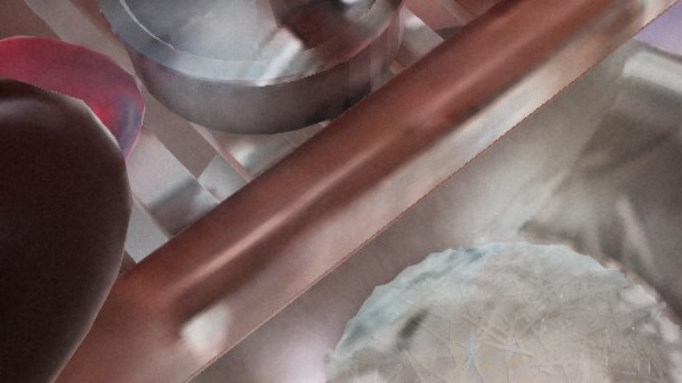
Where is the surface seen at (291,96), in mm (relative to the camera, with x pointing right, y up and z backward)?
(-19, 36, -517)

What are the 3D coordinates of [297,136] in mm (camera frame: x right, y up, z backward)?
(-19, 24, -599)

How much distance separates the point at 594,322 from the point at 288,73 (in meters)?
0.197

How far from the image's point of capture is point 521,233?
2.109ft

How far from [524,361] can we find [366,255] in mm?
90

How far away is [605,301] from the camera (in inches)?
24.12

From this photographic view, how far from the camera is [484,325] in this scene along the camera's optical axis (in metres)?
0.604

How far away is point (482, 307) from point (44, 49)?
22.1 centimetres

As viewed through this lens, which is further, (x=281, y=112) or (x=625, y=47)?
(x=625, y=47)

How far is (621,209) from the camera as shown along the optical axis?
630 millimetres

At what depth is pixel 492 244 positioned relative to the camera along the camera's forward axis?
638 millimetres

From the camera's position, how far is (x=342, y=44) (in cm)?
50.4

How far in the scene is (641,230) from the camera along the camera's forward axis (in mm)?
627

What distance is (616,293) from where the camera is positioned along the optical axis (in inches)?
24.30

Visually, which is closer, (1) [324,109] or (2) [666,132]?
(1) [324,109]

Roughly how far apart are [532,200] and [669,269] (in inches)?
2.77

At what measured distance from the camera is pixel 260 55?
50.7 centimetres

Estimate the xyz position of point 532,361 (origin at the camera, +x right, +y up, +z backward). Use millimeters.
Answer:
(83, -74, -592)

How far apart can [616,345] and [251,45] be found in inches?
8.49

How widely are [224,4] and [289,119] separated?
5.1 centimetres
